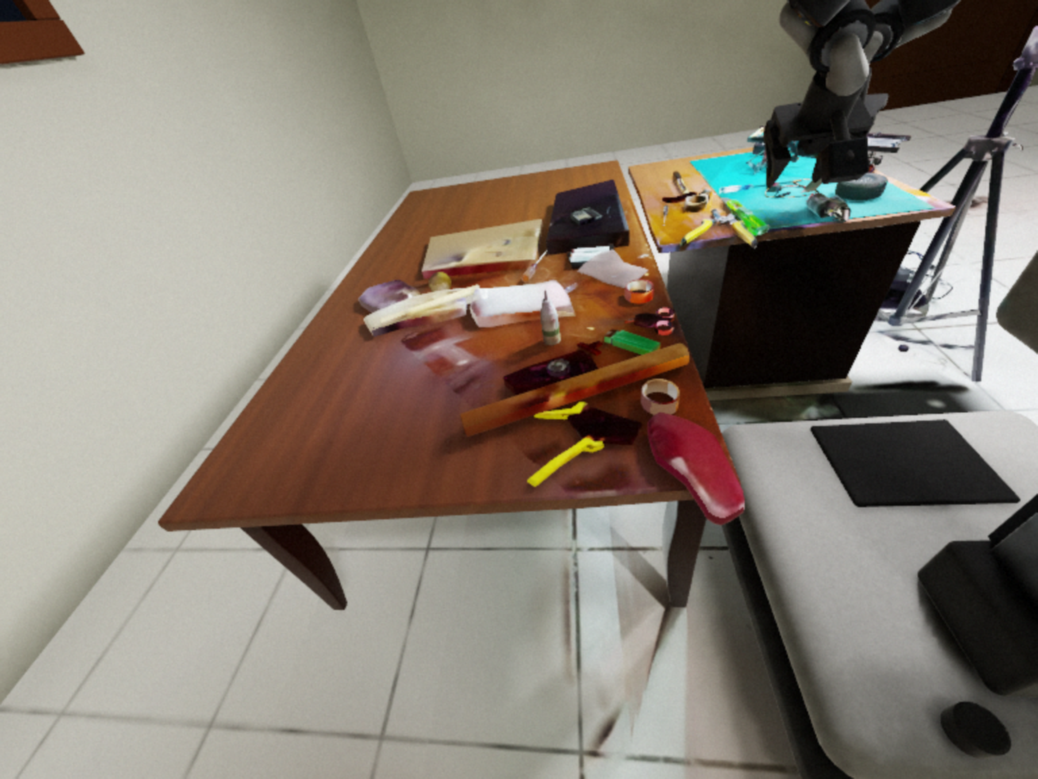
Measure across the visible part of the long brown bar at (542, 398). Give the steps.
Real size ≈ 29.3 cm
Endpoints: (462, 425), (687, 351)
Size in the image = √((687 − 462)² + (425 − 351)²) = 237 px
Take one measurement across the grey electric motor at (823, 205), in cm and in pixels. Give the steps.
Real size ≈ 7.9 cm
Endpoints: (805, 201), (850, 212)
Size in the image = √((850 − 805)² + (212 − 201)²) = 46 px
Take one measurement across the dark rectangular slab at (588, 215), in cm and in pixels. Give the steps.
Real size ≈ 15.4 cm
Endpoints: (550, 220), (624, 212)
Size in the image = √((624 − 550)² + (220 − 212)²) = 74 px
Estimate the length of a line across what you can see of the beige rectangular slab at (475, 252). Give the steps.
Real size ≈ 24.5 cm
Endpoints: (424, 261), (540, 242)
Size in the image = √((540 − 424)² + (261 − 242)²) = 118 px
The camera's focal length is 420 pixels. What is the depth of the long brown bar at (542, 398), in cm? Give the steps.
Distance from the camera = focal length × real size ÷ size in the image = 420 × 29.3 ÷ 237 = 51.9 cm
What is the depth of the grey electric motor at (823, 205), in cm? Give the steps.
Distance from the camera = focal length × real size ÷ size in the image = 420 × 7.9 ÷ 46 = 72.1 cm
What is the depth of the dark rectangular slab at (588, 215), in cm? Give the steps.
Distance from the camera = focal length × real size ÷ size in the image = 420 × 15.4 ÷ 74 = 87.4 cm
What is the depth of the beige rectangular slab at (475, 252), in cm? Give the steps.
Distance from the camera = focal length × real size ÷ size in the image = 420 × 24.5 ÷ 118 = 87.2 cm
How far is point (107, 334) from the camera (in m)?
0.979
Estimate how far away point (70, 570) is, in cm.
88.0
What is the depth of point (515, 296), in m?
0.694
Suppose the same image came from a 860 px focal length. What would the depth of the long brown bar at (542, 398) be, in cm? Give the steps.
Distance from the camera = focal length × real size ÷ size in the image = 860 × 29.3 ÷ 237 = 106.3 cm
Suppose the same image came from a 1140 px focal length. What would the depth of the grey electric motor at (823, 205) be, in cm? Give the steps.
Distance from the camera = focal length × real size ÷ size in the image = 1140 × 7.9 ÷ 46 = 195.8 cm
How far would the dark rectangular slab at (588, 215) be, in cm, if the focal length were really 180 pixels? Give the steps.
Distance from the camera = focal length × real size ÷ size in the image = 180 × 15.4 ÷ 74 = 37.5 cm
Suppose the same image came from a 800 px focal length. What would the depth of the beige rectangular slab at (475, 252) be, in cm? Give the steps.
Distance from the camera = focal length × real size ÷ size in the image = 800 × 24.5 ÷ 118 = 166.1 cm
